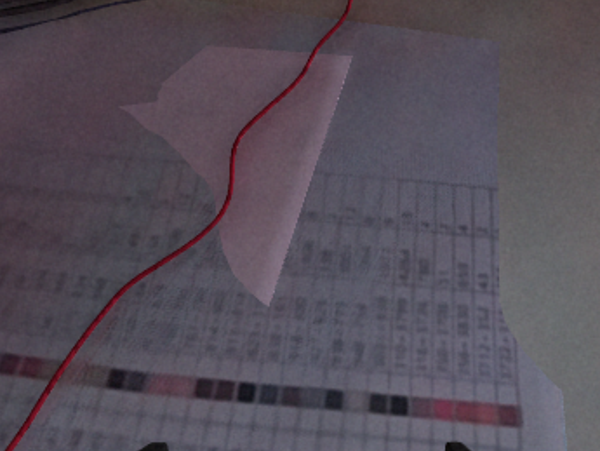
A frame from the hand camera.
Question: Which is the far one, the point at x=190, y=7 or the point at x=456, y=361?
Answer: the point at x=190, y=7

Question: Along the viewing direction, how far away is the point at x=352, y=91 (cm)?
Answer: 25.5cm

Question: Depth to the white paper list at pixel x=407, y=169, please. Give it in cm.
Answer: 23.9cm

